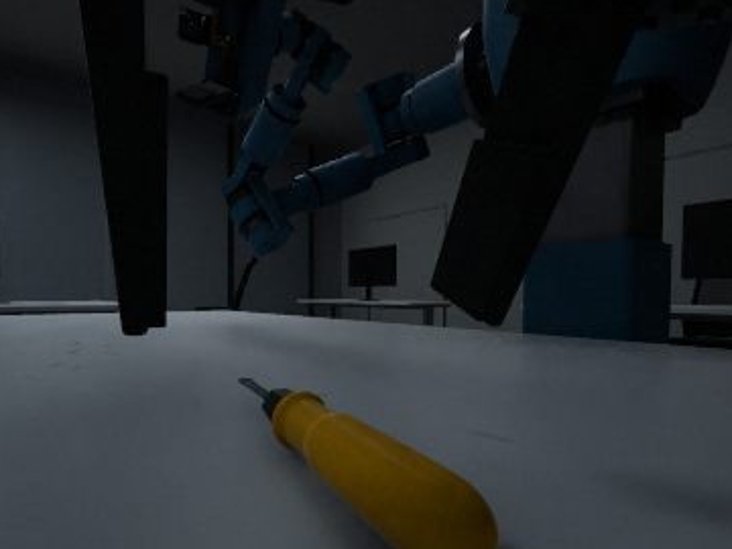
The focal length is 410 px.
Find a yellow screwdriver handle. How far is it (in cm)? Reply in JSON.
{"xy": [417, 507], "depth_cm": 7.0}
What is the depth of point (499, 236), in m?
0.094
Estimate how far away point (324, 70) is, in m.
0.588
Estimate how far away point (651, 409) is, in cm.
18.0
